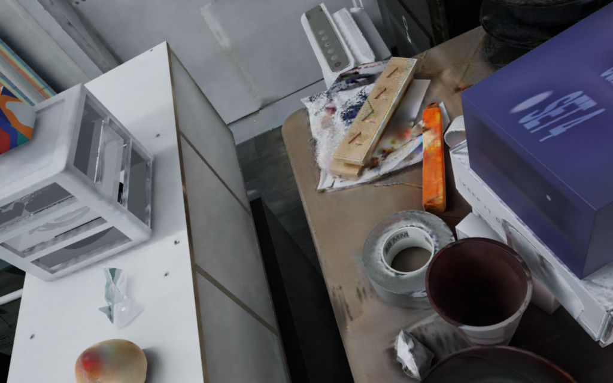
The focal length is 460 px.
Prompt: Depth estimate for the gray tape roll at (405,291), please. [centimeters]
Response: approximately 52.9 cm

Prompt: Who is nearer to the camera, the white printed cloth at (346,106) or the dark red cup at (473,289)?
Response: the dark red cup

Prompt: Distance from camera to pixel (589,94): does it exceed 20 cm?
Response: yes

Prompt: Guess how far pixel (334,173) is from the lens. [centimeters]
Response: approximately 72.7 cm

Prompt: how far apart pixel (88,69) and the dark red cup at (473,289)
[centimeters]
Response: approximately 151.3 cm

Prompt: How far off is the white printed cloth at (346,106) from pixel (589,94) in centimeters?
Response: approximately 48.1 cm

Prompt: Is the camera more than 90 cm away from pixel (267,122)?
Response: yes

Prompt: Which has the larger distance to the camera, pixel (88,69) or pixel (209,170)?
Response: pixel (88,69)

